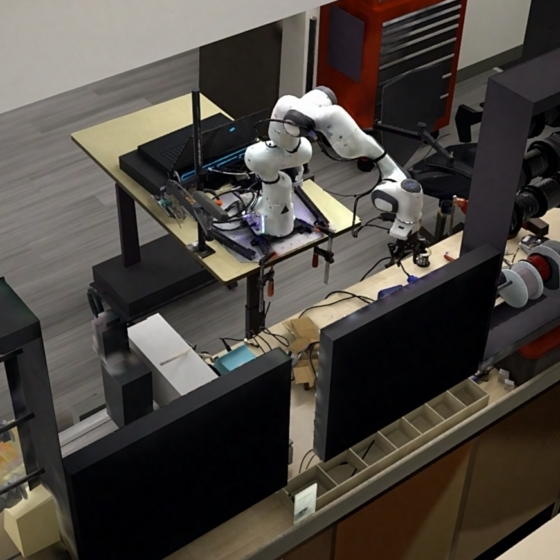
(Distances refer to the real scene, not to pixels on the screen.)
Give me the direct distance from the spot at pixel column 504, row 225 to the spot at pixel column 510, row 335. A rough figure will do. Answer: Around 57 cm, point to point.
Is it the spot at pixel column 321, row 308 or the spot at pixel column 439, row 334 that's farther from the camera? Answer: The more distant is the spot at pixel column 321, row 308.
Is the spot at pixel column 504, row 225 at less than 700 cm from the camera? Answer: yep
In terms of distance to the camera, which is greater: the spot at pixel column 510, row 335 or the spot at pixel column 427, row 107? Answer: The spot at pixel column 427, row 107 is the farther one.
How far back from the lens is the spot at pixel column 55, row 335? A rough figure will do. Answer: I'd estimate 506 cm.
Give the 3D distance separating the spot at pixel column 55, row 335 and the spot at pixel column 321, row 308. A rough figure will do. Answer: Just about 172 cm.
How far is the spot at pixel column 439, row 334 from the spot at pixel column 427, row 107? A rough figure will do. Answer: approx 253 cm
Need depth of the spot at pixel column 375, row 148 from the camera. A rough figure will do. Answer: 369 cm from the camera.
